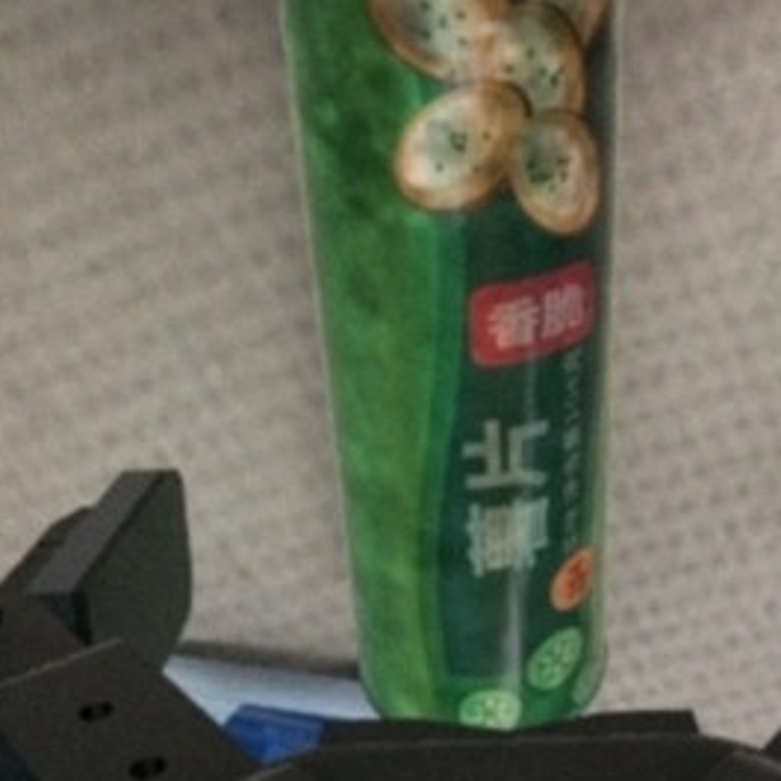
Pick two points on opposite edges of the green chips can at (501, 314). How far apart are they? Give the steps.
Actual span ≈ 6.3 cm
Endpoints: (318, 320), (615, 311)
Span in the image = √((615 - 318)² + (320 - 311)²) = 297 px
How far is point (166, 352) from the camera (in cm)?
29.2
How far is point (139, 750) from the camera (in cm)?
7.7
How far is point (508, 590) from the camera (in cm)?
24.8
